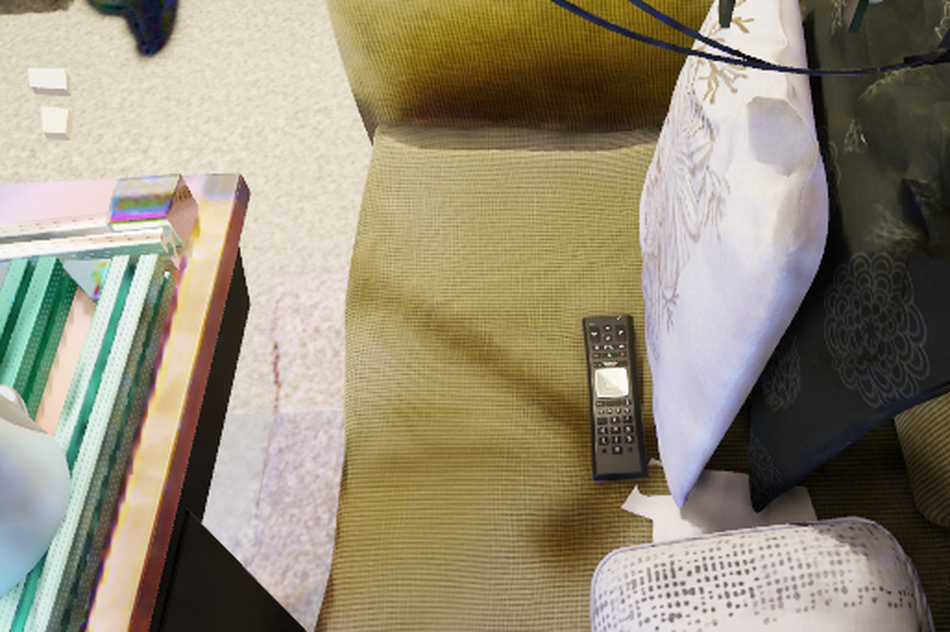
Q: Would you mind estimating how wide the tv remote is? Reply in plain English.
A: The span of the tv remote from edge to edge is 5.1 centimeters.
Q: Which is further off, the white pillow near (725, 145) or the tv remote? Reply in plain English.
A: Of the white pillow near (725, 145) and the tv remote, the camera is farther from the tv remote.
